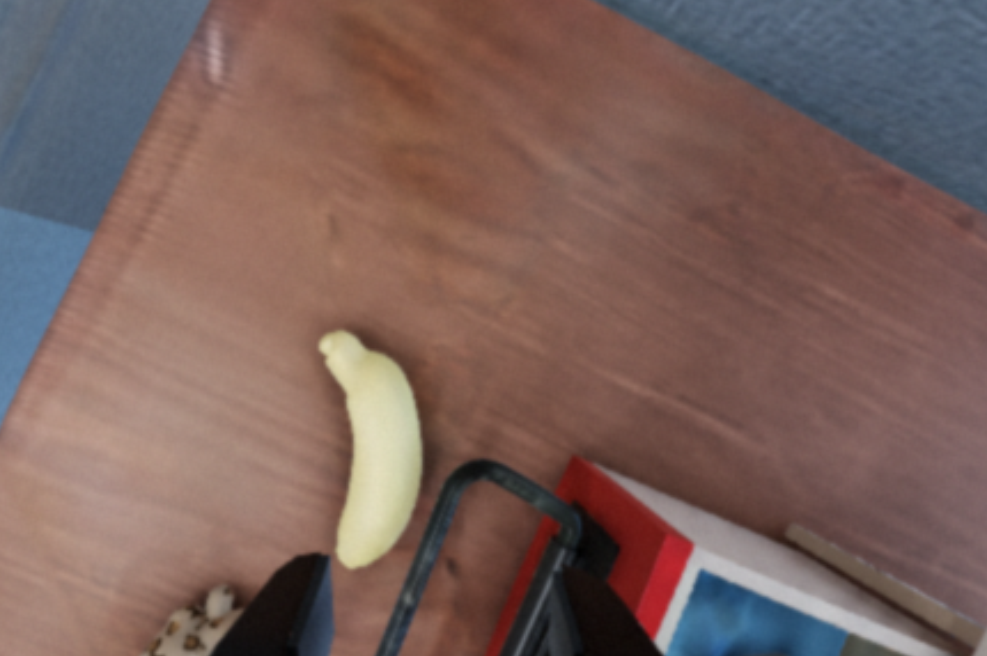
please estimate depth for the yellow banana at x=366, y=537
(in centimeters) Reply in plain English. 21.4 cm.
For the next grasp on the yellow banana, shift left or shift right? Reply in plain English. For the yellow banana, it's left.
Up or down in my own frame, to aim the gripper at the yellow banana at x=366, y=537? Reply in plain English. It's down.
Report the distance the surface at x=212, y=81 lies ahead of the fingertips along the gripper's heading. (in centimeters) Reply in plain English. It's 13.6 cm.
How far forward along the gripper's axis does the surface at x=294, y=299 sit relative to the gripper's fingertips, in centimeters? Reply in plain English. That'd be 12.0 cm.
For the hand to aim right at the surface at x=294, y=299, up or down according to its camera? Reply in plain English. Move the hand up.
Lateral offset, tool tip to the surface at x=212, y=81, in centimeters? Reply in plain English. Roughly 9.9 cm left.
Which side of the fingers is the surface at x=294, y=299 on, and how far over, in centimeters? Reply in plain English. About 6.4 cm left, I think.
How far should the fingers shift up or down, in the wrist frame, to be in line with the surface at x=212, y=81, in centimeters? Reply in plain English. It's 14.4 cm up.
